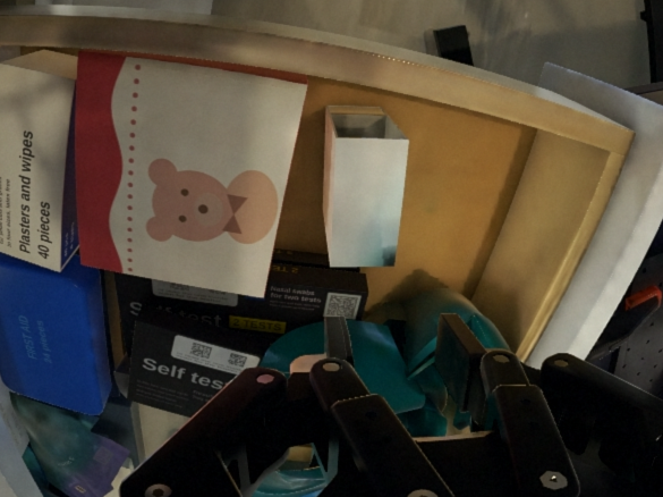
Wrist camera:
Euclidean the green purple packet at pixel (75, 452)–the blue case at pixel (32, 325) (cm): 15.7
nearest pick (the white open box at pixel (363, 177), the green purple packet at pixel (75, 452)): white open box
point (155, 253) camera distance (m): 0.247
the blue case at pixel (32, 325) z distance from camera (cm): 28.6
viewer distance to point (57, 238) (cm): 25.2
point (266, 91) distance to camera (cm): 20.2
